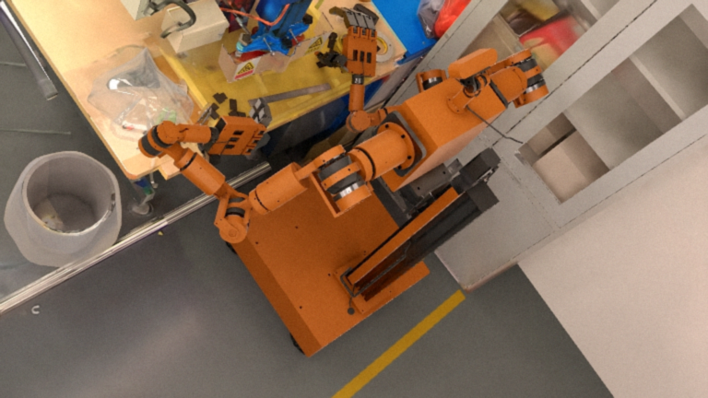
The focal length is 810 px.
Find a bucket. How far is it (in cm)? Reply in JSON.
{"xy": [50, 214], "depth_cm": 305.6}
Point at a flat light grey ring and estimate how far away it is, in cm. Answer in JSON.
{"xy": [381, 59], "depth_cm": 294.4}
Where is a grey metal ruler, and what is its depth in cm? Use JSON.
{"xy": [314, 90], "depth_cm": 277.9}
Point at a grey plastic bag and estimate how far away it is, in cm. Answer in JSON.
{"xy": [430, 11], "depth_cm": 309.4}
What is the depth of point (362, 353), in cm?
332.9
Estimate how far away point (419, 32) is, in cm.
310.5
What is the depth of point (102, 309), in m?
2.993
